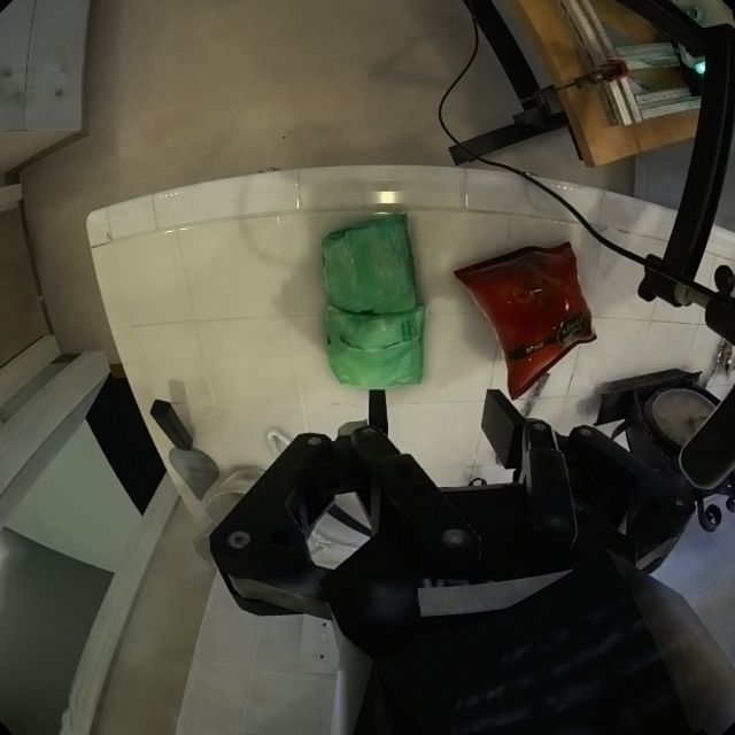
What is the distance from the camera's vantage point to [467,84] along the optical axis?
2.913ft

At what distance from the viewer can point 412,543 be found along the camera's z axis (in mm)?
77

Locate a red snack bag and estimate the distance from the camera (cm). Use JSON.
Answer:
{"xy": [539, 316], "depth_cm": 27.4}

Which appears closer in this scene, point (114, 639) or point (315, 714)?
point (315, 714)

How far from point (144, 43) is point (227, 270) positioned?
140.9 centimetres

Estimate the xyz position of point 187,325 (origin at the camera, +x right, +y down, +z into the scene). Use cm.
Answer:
(-20.2, -4.7, 35.8)

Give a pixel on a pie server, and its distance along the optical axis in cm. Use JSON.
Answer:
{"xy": [202, 476], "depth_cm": 47.7}

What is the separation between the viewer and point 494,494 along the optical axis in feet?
0.303

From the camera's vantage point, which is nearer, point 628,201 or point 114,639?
point 628,201

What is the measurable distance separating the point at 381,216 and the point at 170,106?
1.249m

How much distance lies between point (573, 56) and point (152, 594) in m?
1.122

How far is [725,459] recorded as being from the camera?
0.108m

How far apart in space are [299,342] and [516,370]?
220mm

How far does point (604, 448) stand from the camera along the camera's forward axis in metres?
0.103

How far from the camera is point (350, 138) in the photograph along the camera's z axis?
1002 millimetres

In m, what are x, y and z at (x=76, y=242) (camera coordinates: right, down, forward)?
(-1.304, -0.558, 1.128)

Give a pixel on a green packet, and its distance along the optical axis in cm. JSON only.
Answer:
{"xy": [391, 317], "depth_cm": 33.6}

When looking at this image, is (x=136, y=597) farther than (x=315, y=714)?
Yes

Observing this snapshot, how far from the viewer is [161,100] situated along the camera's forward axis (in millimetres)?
878

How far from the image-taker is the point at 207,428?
43.2cm
